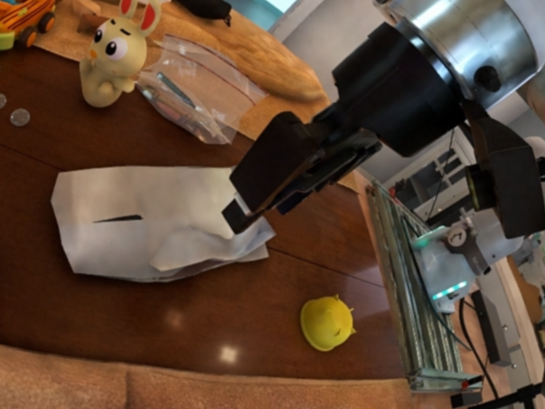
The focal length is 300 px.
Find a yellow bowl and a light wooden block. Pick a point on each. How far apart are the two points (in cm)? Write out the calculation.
Yellow bowl: at (321, 321), depth ≈ 29.2 cm
Light wooden block: at (79, 4), depth ≈ 26.9 cm
Difference across the image ≈ 51.9 cm
Depth difference = 29.2 − 26.9 = 2.3 cm
Distance = √(difference across the image² + depth difference²) = √(51.9² + 2.3²) = 52.0 cm
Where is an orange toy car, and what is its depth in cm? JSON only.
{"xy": [13, 25], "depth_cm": 16.9}
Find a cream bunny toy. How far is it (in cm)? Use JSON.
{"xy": [119, 42], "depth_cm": 19.7}
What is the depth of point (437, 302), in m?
0.57
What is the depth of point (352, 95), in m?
0.15
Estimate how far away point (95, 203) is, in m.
0.19
